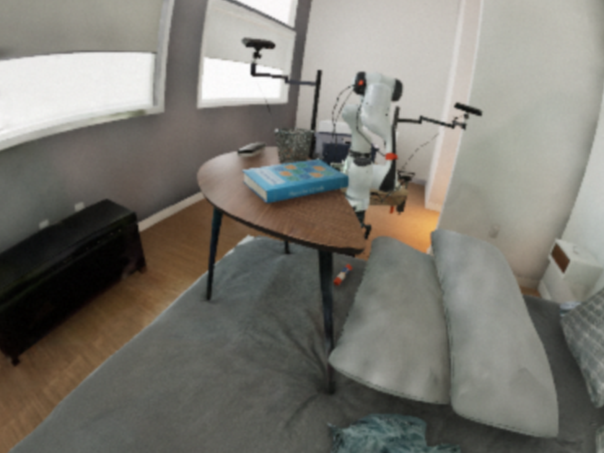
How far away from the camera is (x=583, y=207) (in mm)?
1421

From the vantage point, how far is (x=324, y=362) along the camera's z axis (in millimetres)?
804

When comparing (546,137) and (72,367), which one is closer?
(72,367)

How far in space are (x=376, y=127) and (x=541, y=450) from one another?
123.3 cm

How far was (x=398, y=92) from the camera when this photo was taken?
103.2cm

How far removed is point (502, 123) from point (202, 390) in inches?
90.42

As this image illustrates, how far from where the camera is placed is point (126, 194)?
6.949 feet

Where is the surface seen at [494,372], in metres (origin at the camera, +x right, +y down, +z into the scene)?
(0.461, 0.368, 0.533)

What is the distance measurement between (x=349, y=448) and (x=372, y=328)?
0.320 m

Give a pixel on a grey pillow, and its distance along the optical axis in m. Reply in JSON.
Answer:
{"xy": [484, 387], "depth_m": 0.522}

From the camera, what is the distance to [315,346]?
0.862 m

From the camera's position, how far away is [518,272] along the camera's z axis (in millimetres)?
1973

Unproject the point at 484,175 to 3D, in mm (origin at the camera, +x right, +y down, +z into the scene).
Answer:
(1360, -385, 1829)

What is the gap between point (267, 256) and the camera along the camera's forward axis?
4.355ft

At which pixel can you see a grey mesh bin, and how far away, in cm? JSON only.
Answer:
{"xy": [284, 142], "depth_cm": 86.7}

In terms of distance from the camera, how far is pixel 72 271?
1288 millimetres

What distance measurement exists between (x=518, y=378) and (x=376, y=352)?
1.282 feet

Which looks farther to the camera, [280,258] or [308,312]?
[280,258]

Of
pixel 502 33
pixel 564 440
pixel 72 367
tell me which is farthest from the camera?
pixel 502 33
